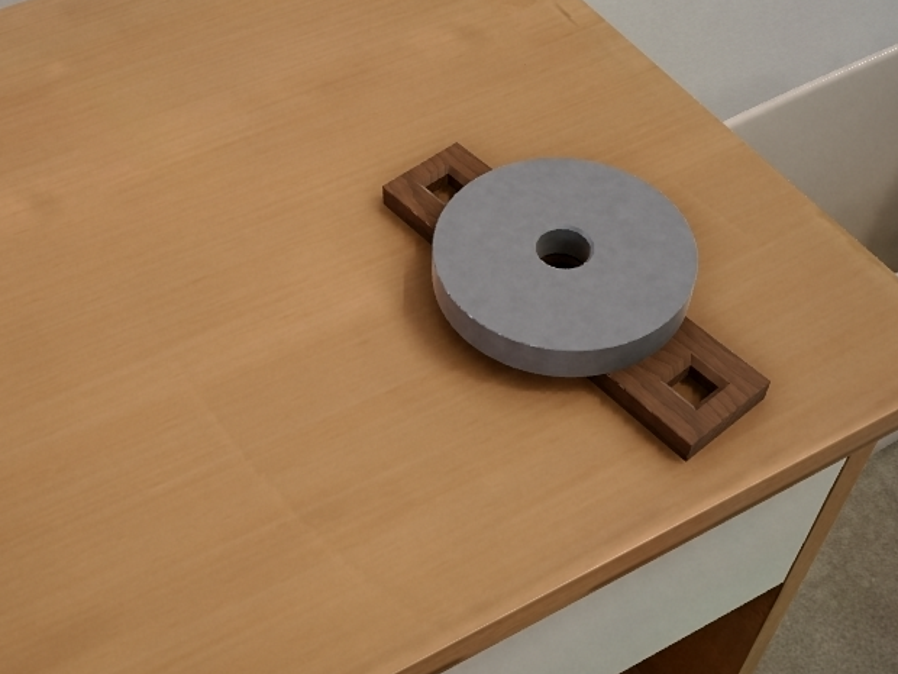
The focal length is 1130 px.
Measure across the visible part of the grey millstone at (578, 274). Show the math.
Actual size ≈ 13.4 cm
Opposite edges: (396, 177), (763, 373)
Size in the image = √((763 − 396)² + (373 − 177)²) = 416 px
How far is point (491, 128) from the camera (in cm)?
41.5
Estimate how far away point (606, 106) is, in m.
0.419
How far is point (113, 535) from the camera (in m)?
0.313
